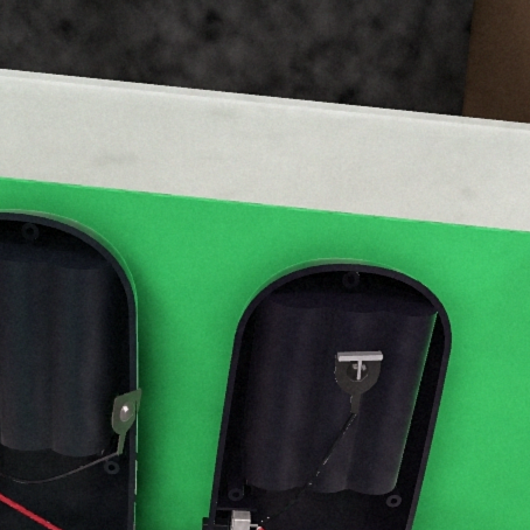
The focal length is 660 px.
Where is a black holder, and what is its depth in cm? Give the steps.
Position in the image: (355, 450)
Edge pixels: (216, 458), (422, 482)
Apparent size = √((422 - 216)² + (482 - 458)²) = 207 px
True size ≈ 5.8 cm
Distance from the camera = focal length · true size / apparent size = 660 · 5.8 / 207 = 18.5 cm
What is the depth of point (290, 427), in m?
0.165
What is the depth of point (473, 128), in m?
0.164
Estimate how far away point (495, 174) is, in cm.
16.8
